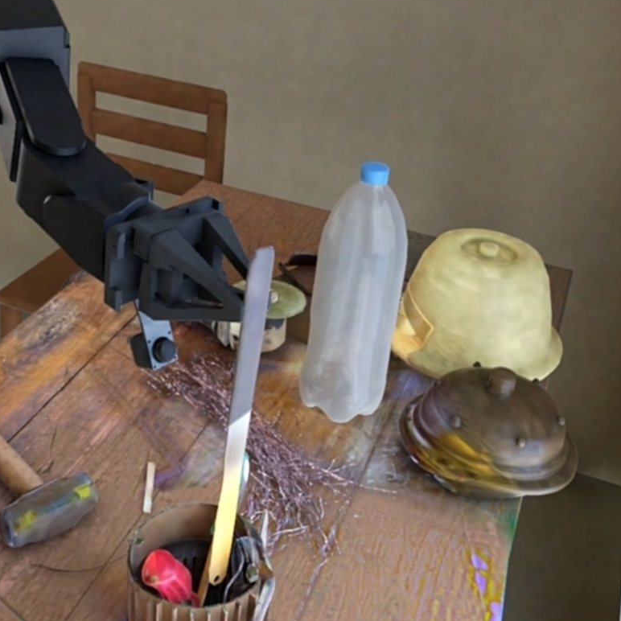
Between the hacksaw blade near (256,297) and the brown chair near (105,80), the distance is 1.44 meters.
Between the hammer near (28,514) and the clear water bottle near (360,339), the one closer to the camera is the hammer.
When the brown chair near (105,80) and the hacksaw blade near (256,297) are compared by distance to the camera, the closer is the hacksaw blade.
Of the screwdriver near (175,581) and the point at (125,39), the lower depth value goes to the screwdriver near (175,581).
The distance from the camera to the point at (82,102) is 1.96 meters.
